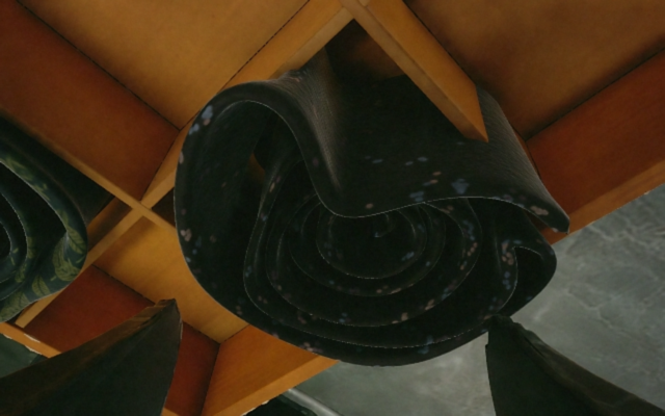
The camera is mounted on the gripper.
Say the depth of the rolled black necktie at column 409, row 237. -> approx. 16.2 centimetres
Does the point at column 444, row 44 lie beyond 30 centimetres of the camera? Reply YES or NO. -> NO
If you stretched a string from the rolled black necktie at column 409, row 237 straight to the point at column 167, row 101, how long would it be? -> approx. 9.5 centimetres
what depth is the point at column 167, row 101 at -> approx. 18.5 centimetres
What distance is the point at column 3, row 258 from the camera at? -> approx. 17.8 centimetres
